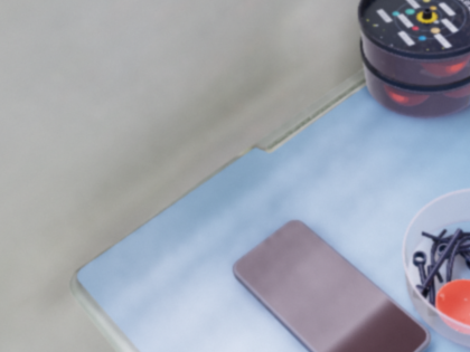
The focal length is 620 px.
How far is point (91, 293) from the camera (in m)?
0.508
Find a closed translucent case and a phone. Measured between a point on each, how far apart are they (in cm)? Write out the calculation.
Closed translucent case: pixel (407, 101), depth ~ 58.3 cm
Phone: pixel (298, 264), depth ~ 49.8 cm
Gap in the image plane ~ 17.7 cm
Depth gap = 58.3 - 49.8 = 8.5 cm
Straight-line distance = sqrt(gap in the image plane**2 + depth gap**2) = sqrt(17.7**2 + 8.5**2) = 19.6 cm
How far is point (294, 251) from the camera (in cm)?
50.5
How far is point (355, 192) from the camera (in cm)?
55.0
